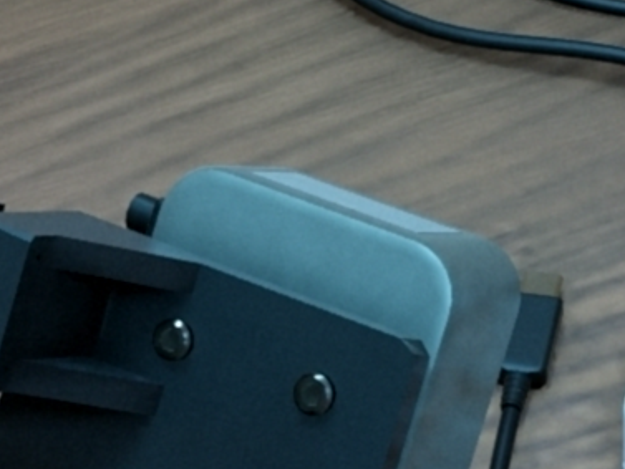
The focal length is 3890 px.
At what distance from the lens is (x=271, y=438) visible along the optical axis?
470 mm

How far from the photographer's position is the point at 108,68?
2.834 ft

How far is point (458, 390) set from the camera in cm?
47.8

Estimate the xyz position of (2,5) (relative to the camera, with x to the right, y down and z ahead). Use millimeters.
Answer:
(-70, -52, 881)

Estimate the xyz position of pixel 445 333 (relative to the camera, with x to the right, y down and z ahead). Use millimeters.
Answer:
(16, 12, 469)

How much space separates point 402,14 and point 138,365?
39.1 cm

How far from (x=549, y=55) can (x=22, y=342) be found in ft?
1.312

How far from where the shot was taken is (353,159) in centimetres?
83.9

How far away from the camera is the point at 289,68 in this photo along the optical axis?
861 mm

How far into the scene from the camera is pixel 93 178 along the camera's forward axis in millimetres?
839

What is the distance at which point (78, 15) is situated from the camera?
34.53 inches

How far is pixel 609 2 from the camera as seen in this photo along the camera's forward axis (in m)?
0.864

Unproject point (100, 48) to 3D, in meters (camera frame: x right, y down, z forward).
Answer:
(-0.047, -0.041, 0.869)

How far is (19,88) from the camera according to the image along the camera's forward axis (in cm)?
86.1

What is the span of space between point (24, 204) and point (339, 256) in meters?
0.367

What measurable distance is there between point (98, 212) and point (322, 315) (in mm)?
368

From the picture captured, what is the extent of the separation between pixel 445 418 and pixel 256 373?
0.025 m
